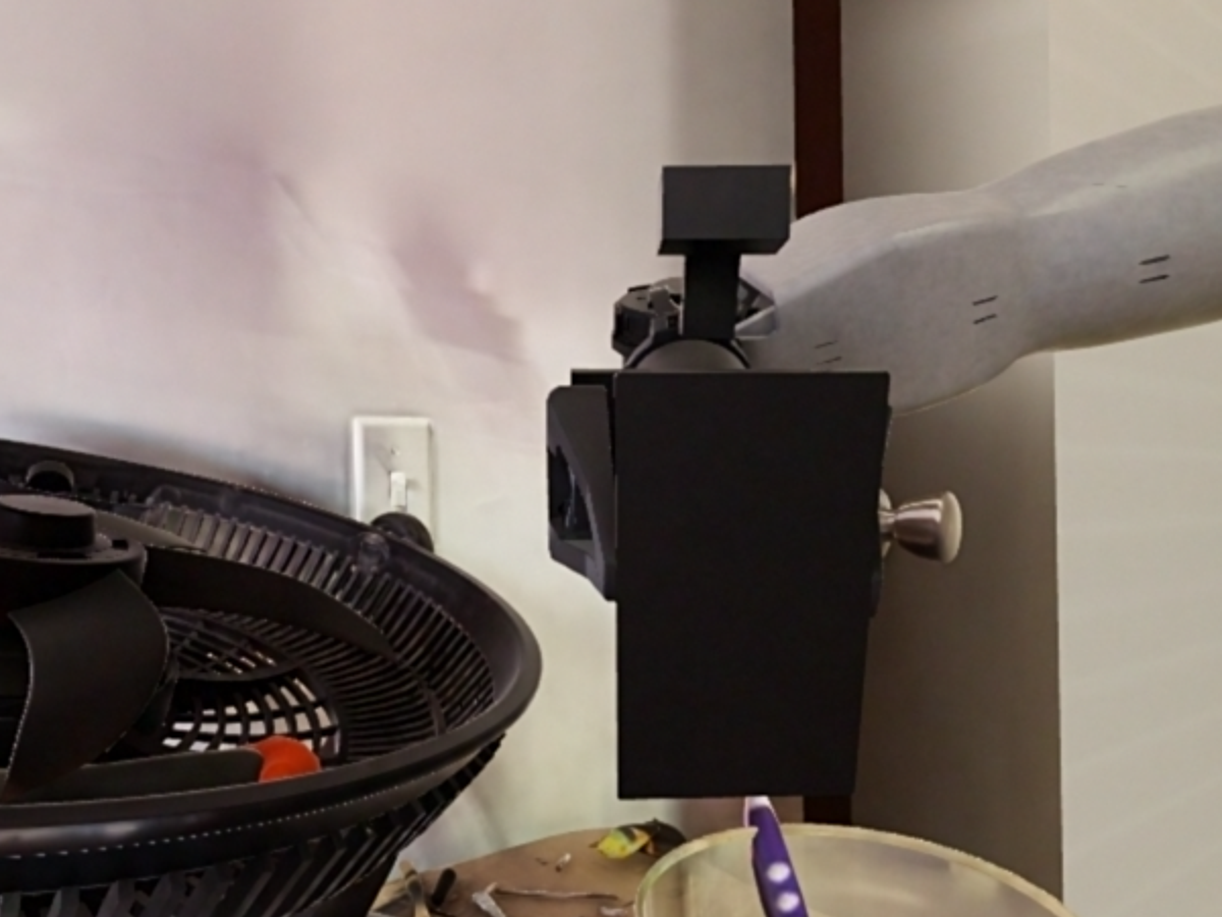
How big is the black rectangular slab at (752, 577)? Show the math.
Actual span ≈ 12.2 cm
Opposite edges: (752, 371), (752, 796)
Span in pixels = 796 − 371 = 425 px
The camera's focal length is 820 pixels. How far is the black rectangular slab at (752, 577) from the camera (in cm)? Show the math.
Distance = focal length × actual span ÷ span in pixels = 820 × 12.2 ÷ 425 = 23.5 cm
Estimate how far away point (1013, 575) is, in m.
1.033
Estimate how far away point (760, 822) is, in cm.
34.6
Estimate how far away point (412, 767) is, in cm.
24.0
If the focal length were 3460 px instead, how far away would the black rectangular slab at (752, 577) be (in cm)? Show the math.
Distance = focal length × actual span ÷ span in pixels = 3460 × 12.2 ÷ 425 = 99.3 cm
